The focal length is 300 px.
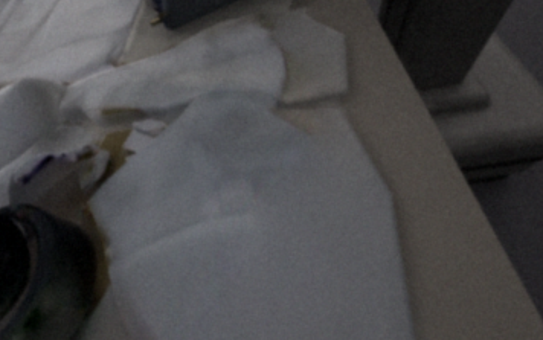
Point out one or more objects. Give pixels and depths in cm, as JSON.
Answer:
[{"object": "black tape roll", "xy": [58, 235], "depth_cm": 23.1}]

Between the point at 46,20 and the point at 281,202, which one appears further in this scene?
the point at 46,20

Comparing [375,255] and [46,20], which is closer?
[375,255]

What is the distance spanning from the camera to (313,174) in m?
0.272

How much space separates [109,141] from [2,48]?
1.138 ft

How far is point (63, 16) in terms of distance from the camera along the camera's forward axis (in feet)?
1.461

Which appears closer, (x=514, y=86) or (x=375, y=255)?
(x=375, y=255)

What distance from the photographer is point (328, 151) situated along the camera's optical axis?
284 millimetres

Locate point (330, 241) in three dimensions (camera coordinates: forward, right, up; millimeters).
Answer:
(249, 40, -51)

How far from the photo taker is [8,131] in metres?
0.296

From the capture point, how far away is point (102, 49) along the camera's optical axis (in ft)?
1.295

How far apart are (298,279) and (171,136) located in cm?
17.8

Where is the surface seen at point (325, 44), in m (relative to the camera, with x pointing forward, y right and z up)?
(0.343, 0.059, 0.147)

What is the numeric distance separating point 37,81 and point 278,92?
11.09 inches

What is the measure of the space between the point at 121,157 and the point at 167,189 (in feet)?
0.291

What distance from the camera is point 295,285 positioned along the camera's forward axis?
238 mm

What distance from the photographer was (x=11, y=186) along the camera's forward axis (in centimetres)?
23.3

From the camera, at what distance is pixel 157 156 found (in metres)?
0.290
